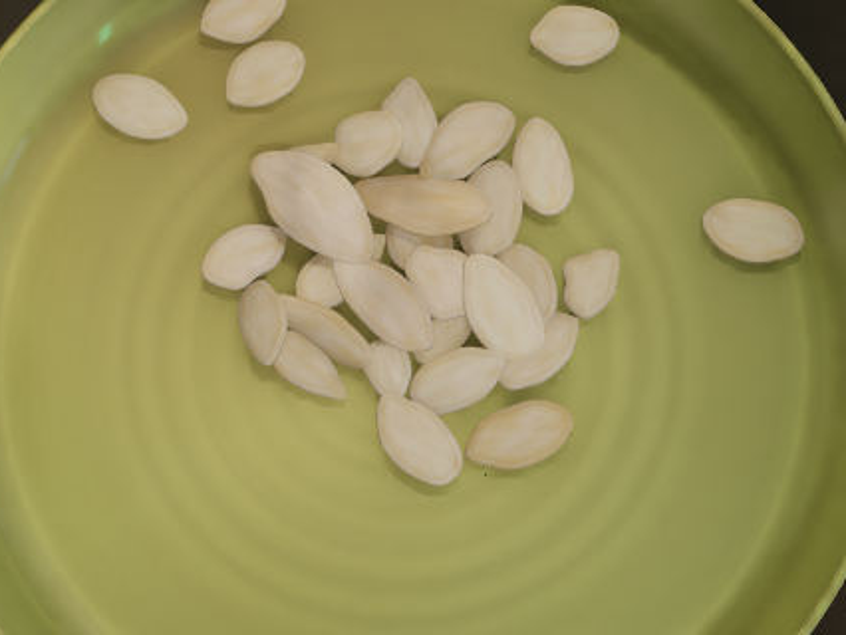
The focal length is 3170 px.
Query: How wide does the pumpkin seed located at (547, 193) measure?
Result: Looks like 1.1 centimetres.
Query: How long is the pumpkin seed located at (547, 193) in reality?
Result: Maybe 1.9 centimetres.
